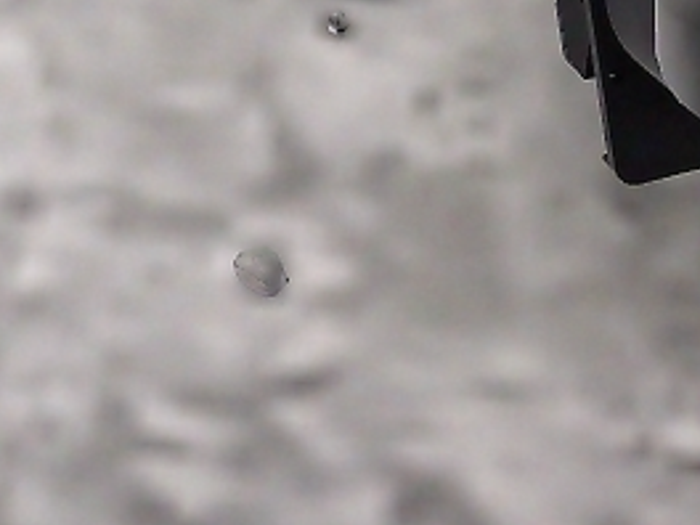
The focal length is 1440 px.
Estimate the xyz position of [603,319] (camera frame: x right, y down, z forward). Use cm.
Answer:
(7.3, 1.7, 41.3)

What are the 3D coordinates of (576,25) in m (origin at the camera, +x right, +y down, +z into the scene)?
(0.060, -0.063, 0.378)

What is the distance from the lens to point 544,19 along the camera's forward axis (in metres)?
0.444

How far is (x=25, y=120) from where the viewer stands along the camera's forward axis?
439mm

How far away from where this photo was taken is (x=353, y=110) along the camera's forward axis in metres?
0.436

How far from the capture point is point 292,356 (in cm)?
41.3

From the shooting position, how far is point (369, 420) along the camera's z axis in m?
0.406

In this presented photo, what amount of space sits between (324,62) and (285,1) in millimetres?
24

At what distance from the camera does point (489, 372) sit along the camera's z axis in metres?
0.409

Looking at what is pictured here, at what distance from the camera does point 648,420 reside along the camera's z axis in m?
0.403

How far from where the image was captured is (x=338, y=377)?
41.1 centimetres

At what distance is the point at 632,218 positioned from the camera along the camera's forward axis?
42.2 centimetres

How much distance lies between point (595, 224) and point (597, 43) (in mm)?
78

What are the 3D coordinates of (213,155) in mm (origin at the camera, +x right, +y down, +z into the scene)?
(-40, -32, 433)
